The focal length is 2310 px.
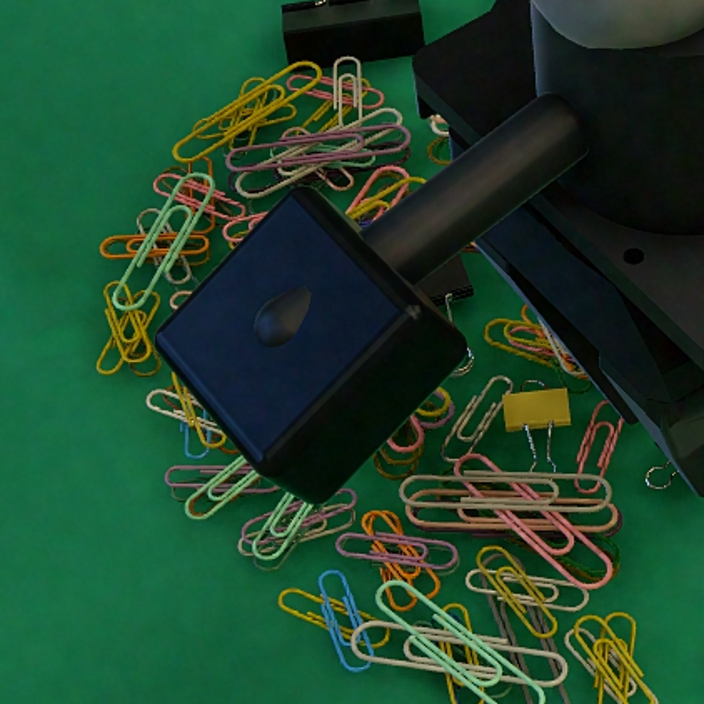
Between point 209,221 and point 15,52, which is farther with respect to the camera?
point 15,52

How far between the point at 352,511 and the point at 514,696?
0.200 feet

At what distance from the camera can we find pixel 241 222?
0.589 meters

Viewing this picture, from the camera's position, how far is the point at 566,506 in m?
0.521

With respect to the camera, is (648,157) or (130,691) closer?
(648,157)

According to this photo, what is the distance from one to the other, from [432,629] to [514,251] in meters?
0.089

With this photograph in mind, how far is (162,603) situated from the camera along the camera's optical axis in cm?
51.7

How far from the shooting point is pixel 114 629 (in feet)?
1.687

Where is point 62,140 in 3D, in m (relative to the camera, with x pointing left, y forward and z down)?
(0.077, 0.616, -0.056)

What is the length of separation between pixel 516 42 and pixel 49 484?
161mm

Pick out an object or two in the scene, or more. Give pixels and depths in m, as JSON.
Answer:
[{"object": "large lilac paper clip", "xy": [347, 152], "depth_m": 0.587}, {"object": "large black binder clip", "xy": [336, 29], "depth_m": 0.612}]

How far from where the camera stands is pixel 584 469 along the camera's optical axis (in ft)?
1.730

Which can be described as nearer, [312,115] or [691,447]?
[691,447]

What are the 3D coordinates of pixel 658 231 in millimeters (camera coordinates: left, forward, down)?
(-57, 426, -22)

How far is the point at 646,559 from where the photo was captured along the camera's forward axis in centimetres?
50.9

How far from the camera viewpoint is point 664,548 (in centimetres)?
51.1

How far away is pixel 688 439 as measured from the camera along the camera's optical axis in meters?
0.465

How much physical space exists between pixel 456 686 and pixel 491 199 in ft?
0.419
